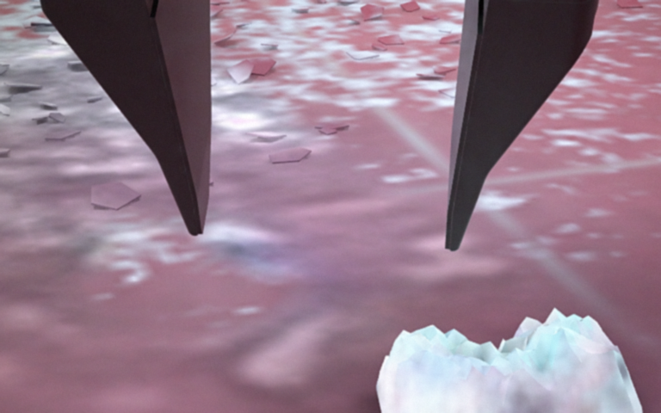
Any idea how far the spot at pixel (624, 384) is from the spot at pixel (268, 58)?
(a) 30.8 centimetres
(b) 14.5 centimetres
a
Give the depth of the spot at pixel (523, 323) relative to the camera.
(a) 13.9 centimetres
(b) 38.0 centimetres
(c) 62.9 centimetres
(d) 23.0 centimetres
b
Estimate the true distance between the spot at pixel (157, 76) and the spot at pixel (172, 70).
0.5 centimetres.
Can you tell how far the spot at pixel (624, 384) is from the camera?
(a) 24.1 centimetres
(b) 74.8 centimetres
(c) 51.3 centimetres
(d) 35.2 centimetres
d
